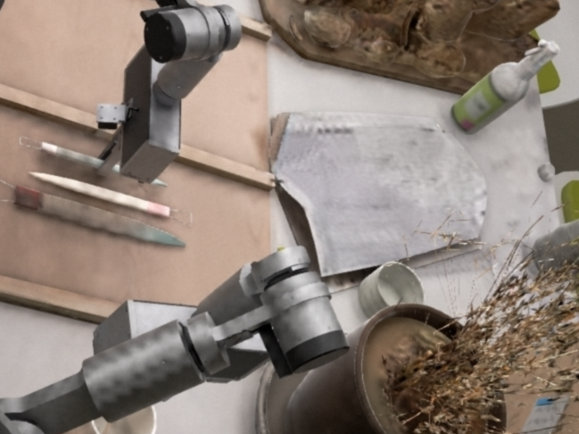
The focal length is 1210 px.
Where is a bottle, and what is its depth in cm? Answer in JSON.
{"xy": [471, 112], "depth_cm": 197.3}
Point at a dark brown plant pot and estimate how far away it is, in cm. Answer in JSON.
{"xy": [438, 399], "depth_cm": 139.5}
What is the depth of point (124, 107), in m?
1.486
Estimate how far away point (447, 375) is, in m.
1.423
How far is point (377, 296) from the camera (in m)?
1.693
